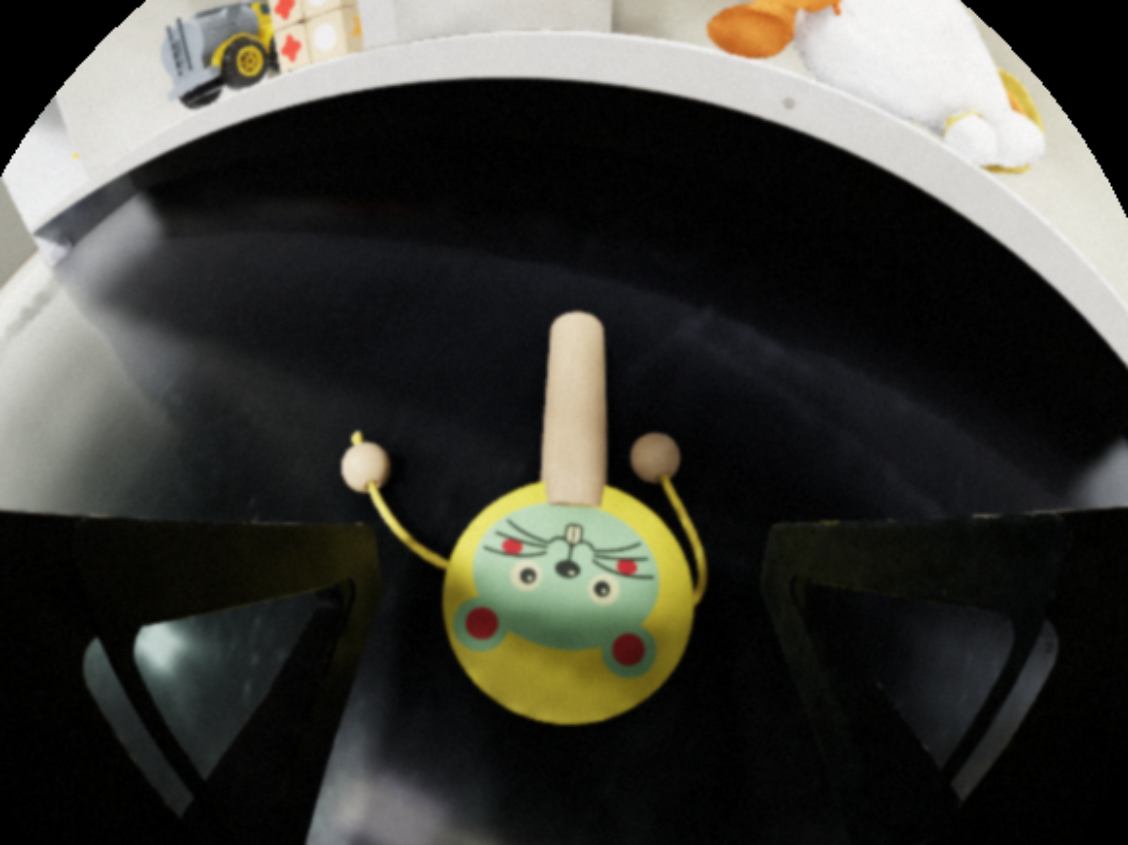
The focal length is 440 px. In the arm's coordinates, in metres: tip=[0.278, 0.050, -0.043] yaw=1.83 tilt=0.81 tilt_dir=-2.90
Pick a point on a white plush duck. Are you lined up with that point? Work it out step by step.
White plush duck: at (750, 35)
Going straight down, the gripper lands at: (573, 573)
Error right in the picture ~ 0.068 m
Error up in the picture ~ 0.162 m
Picture right, in the arm's axes = (cos(yaw), sin(yaw)) = (cos(1.83), sin(1.83)) = (-0.256, 0.967)
Picture up, in the arm's axes = (-sin(yaw), cos(yaw)) = (-0.967, -0.256)
Move = error right * picture right + error up * picture up = 0.068 * (-0.256, 0.967) + 0.162 * (-0.967, -0.256) = (-0.174, 0.024) m
Goal = tip + move = (0.278, 0.050) + (-0.174, 0.024) = (0.104, 0.074) m
Distance to move = sqrt((-0.174)**2 + 0.024**2) = 0.176 m
Lined up (within 0.02 m)? 0.176 >= 0.02, so no
